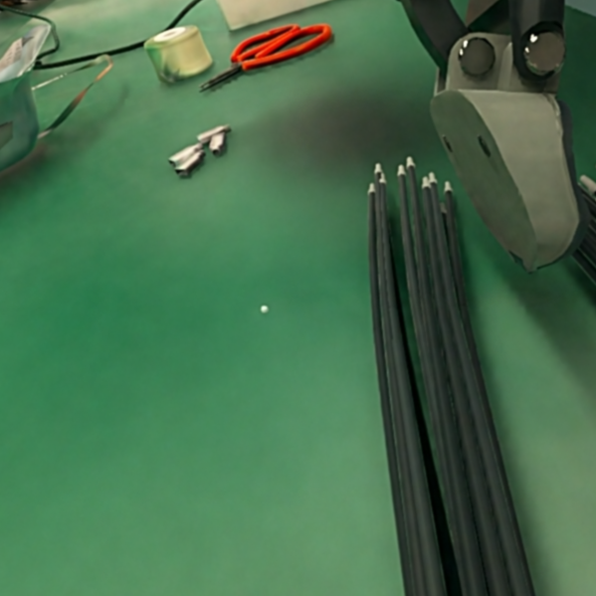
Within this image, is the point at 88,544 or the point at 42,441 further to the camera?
the point at 42,441

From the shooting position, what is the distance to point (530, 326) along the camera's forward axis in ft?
0.515

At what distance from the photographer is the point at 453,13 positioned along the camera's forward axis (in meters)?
0.113

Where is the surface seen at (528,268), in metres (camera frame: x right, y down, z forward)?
(0.055, -0.007, 0.124)

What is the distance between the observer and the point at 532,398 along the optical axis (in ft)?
0.458

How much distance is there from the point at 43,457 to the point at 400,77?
27.8 cm

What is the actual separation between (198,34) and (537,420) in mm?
427

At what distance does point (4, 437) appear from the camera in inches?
7.76

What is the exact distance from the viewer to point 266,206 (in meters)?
0.261

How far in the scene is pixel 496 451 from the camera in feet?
0.327

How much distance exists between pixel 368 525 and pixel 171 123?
327mm

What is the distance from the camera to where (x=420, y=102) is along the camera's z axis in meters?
0.296

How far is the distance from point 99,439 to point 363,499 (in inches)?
3.55

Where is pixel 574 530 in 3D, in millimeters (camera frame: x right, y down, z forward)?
(60, 50, 113)

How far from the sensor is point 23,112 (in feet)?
1.292

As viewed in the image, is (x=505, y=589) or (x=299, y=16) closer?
(x=505, y=589)

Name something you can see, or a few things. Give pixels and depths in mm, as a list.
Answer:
- tape roll (169, 53): 446 mm

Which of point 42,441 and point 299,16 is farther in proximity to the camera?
point 299,16
